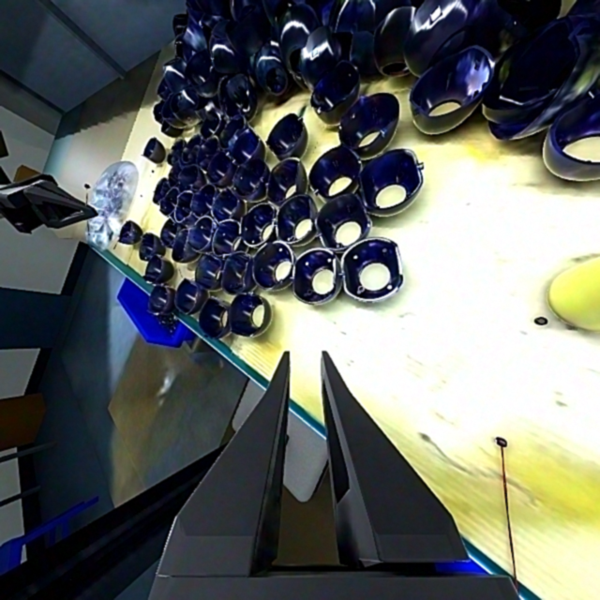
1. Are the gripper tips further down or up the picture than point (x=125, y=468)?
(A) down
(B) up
(B)
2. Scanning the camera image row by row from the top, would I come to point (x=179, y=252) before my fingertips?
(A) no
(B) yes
(B)
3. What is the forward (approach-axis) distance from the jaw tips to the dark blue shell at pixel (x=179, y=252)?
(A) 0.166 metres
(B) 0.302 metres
(B)
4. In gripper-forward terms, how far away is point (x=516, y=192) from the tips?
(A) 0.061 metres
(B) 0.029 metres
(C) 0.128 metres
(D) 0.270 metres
(C)
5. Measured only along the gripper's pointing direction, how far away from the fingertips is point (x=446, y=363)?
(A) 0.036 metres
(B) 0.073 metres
(A)
